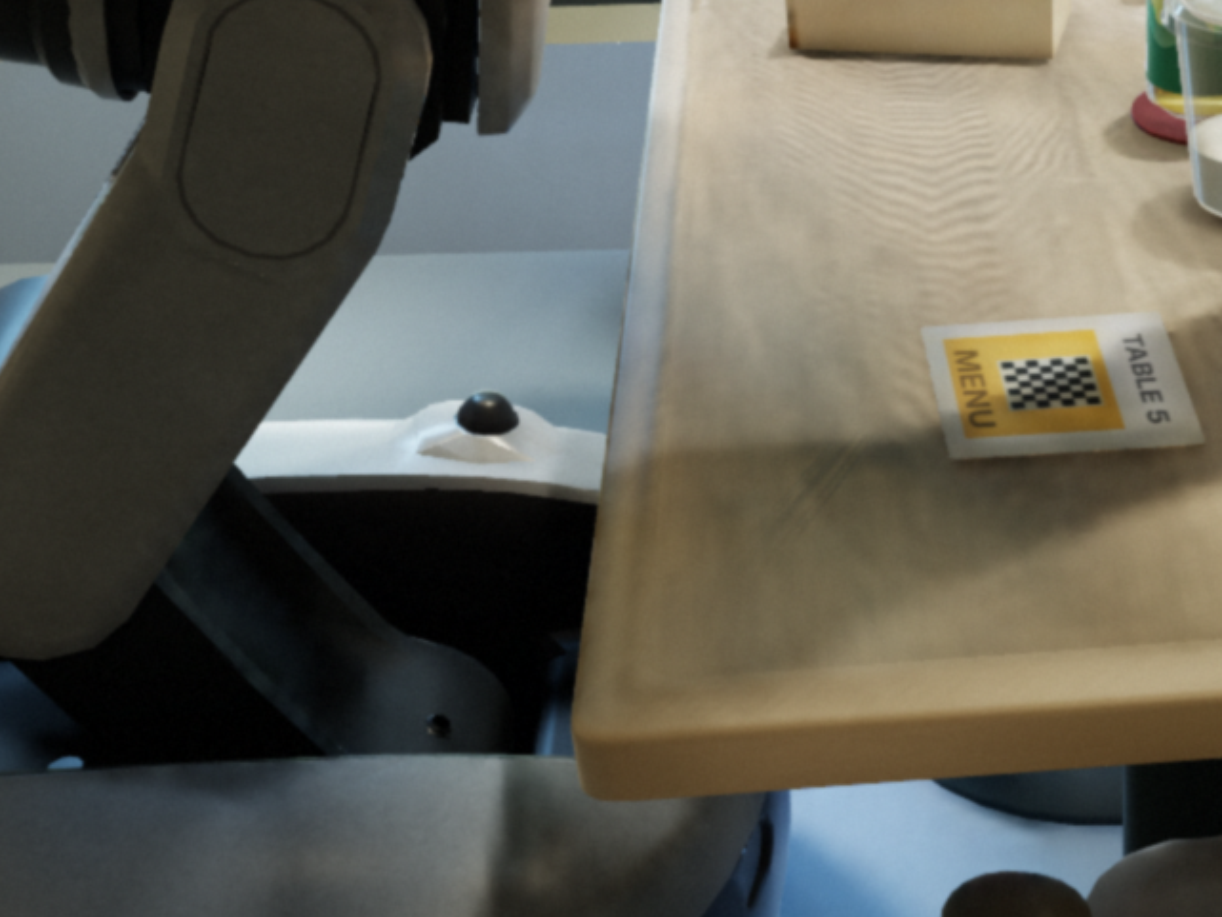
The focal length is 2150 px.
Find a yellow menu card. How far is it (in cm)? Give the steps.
Position in the image: (1047, 391)
Edge pixels: (936, 394), (1183, 378)
Apparent size = sqrt((1183 - 936)^2 + (394 - 378)^2) = 248 px
Real size: about 11.0 cm
Depth = focal length * real size / apparent size = 2150 * 11.0 / 248 = 95.4 cm
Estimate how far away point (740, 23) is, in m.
1.355
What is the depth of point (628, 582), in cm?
84.7
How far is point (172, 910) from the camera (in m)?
1.221
